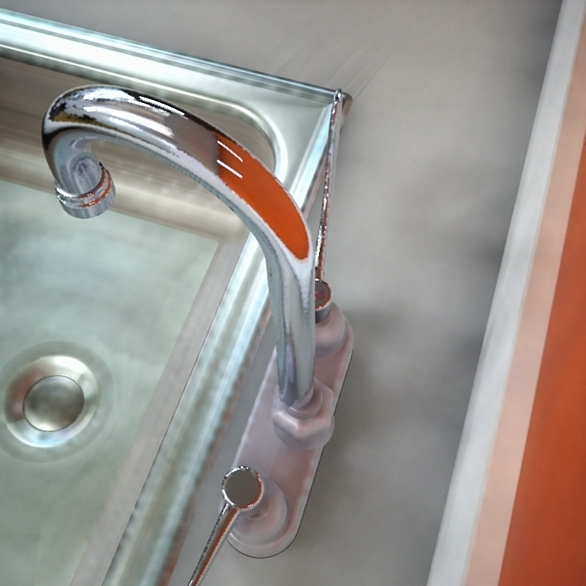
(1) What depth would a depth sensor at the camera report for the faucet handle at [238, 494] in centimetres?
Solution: about 33.3cm
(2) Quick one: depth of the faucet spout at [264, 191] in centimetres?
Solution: about 21.6cm
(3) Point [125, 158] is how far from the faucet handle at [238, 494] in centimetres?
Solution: about 35.7cm
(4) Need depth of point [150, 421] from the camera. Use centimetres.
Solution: about 53.3cm
